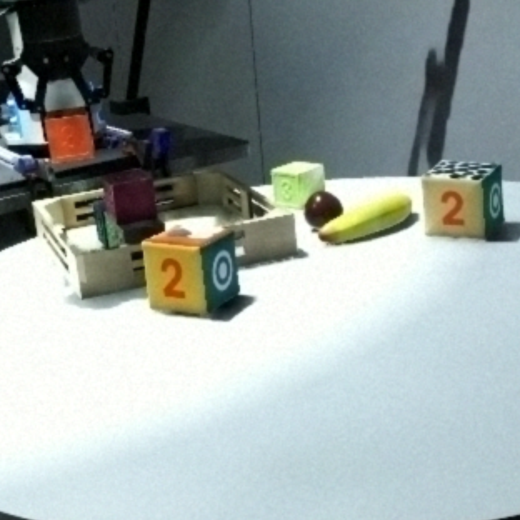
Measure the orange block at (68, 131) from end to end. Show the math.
Physical size ~ 6.5 cm
Edge pixels: (65, 108), (73, 159)
Apparent size = sqrt((73 - 65)**2 + (159 - 108)**2) = 52 px
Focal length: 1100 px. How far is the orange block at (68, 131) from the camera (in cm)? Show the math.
Distance = focal length * physical size / apparent size = 1100 * 6.5 / 52 = 137.5 cm
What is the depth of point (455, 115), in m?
2.264
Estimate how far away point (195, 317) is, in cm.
120.5
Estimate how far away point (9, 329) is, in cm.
123.3
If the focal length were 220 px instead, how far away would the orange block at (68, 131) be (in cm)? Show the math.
Distance = focal length * physical size / apparent size = 220 * 6.5 / 52 = 27.5 cm
